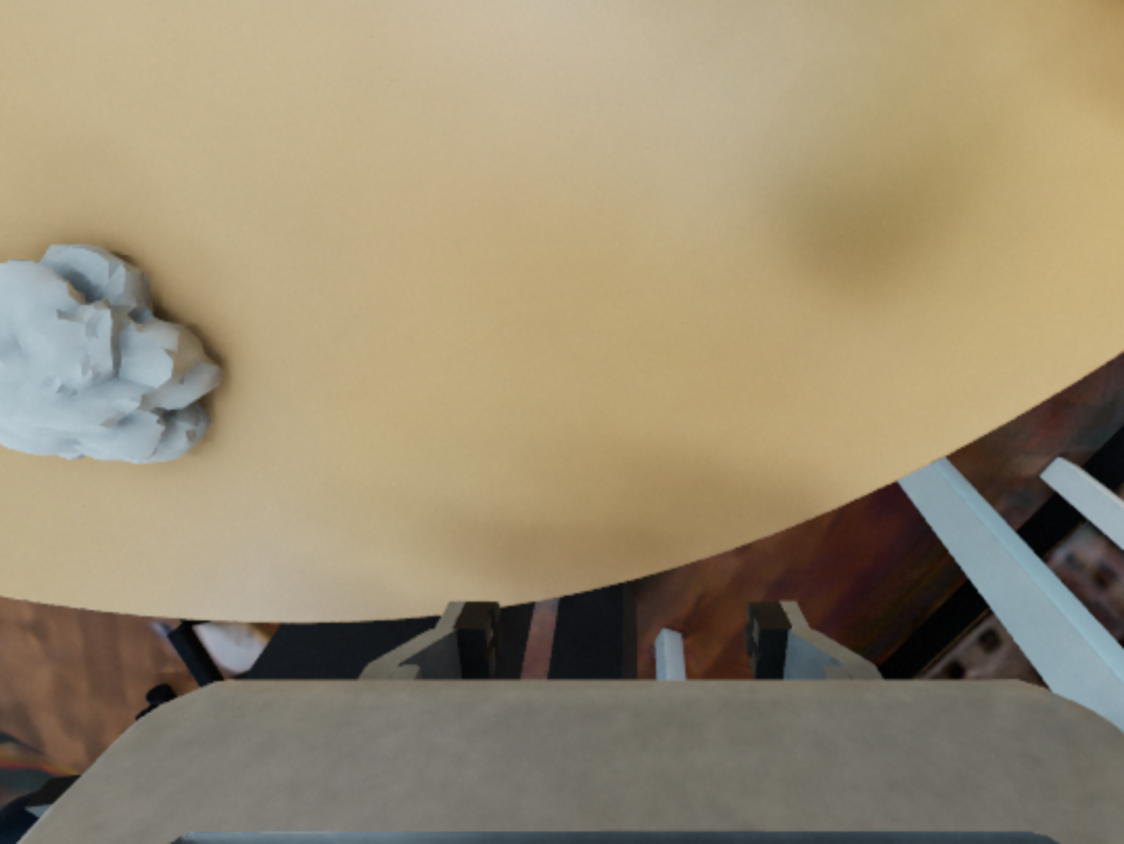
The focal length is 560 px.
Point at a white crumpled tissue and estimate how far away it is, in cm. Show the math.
Location: (105, 389)
Opposite edges: (94, 247), (94, 459)
Span in the image = 459 - 247 = 212 px
Physical span ~ 7.3 cm
Depth = focal length * physical span / span in the image = 560 * 7.3 / 212 = 19.3 cm
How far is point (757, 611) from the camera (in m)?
0.167
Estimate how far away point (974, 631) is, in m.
1.241
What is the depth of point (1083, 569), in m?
1.066
